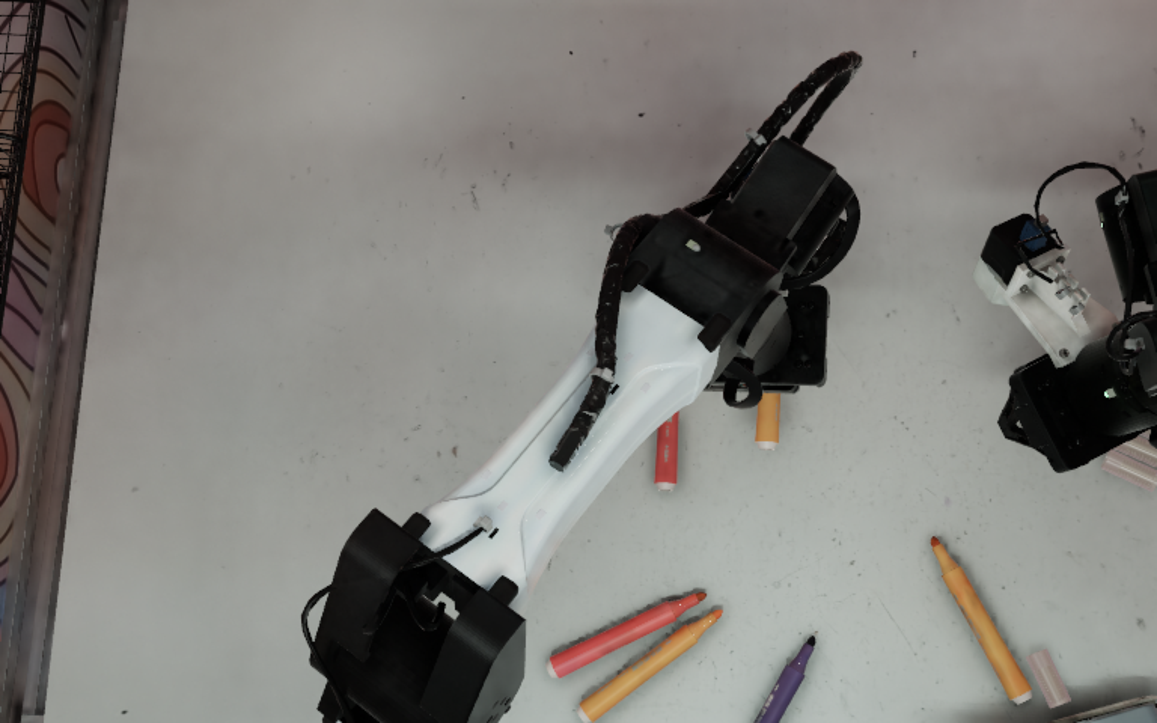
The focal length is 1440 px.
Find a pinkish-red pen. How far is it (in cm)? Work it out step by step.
Location: (648, 618)
Edges: (548, 671), (704, 593)
Size in the image = √((704 - 548)² + (671 - 593)²) = 174 px
Real size ≈ 12.2 cm
Depth = focal length · real size / size in the image = 1440 · 12.2 / 174 = 101.0 cm
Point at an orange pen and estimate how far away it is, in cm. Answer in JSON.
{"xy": [761, 439], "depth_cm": 99.2}
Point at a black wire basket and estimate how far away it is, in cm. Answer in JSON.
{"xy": [17, 137], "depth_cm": 81.7}
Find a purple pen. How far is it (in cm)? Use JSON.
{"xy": [772, 705], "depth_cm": 98.0}
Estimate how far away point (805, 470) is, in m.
1.029
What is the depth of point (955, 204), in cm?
105.8
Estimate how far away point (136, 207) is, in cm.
115.4
